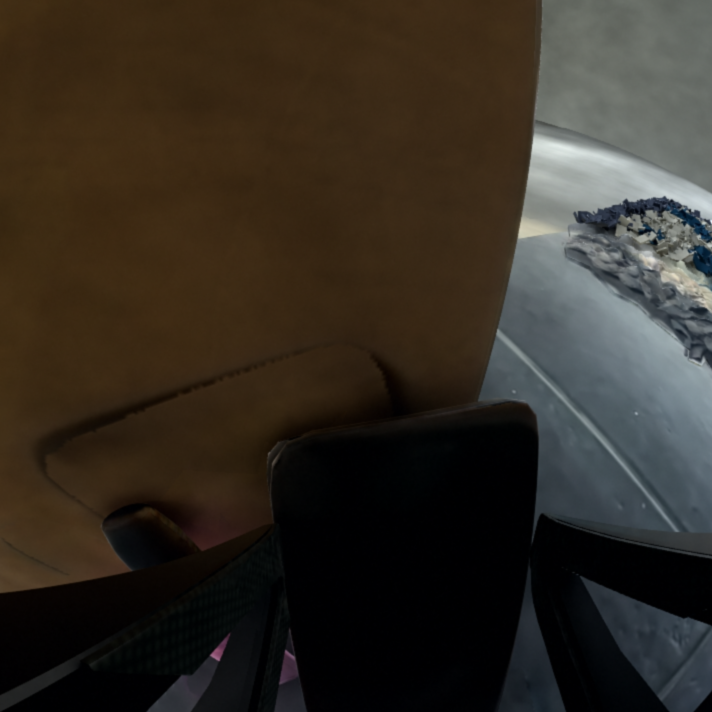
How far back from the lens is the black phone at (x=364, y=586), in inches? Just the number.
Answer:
3.0
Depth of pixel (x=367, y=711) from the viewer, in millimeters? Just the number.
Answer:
77
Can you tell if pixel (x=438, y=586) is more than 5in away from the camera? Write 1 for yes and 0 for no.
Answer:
0
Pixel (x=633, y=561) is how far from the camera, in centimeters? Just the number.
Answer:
3.8
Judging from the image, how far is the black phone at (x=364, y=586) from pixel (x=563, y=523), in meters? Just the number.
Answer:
0.048
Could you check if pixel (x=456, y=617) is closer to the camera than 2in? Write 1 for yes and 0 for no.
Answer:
0
